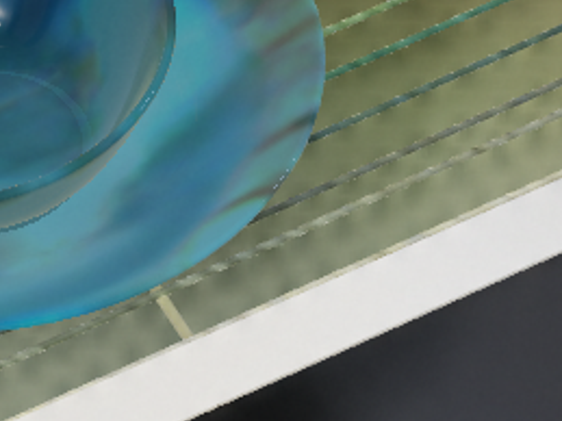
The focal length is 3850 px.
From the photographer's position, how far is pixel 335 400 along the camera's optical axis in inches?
34.98

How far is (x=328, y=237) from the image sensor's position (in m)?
1.344

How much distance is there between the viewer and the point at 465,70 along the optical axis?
51.16 inches

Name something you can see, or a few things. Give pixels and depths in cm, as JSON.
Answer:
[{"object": "blue bowl", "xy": [14, 92], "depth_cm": 129.1}]

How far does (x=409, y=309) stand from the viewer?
2.899 feet

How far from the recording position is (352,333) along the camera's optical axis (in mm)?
880

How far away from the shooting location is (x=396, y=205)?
53.23 inches

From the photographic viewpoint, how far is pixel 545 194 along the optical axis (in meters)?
0.904

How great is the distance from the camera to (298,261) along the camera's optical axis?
133.8 cm

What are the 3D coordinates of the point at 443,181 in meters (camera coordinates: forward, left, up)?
(1.358, -0.057, 0.010)
